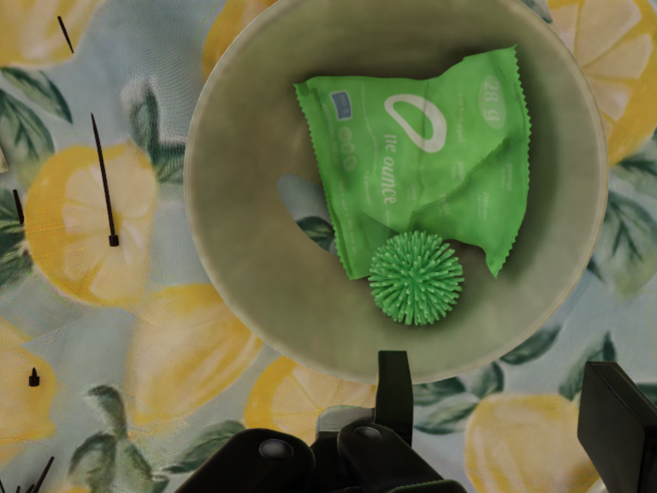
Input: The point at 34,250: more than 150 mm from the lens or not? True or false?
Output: true
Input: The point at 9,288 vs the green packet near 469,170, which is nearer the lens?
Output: the green packet near 469,170
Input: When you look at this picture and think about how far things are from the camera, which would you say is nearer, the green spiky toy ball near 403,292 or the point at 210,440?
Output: the green spiky toy ball near 403,292
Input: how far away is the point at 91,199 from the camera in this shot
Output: 300 mm
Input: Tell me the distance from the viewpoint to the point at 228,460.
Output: 111 mm
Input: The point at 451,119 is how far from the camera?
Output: 248 mm
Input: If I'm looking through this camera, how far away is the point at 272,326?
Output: 247 mm
